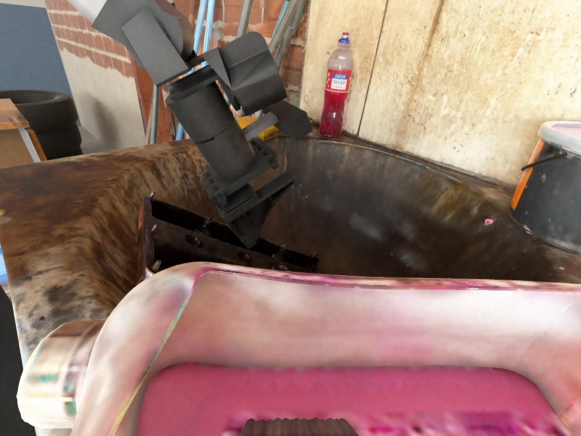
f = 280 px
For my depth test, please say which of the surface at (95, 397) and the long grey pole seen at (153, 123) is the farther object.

I'd go with the long grey pole seen at (153, 123).

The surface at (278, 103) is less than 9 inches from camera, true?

nope

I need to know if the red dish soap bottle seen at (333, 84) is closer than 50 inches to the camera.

yep

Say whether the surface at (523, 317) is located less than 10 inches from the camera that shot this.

yep

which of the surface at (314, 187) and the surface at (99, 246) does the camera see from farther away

The surface at (314, 187) is further.

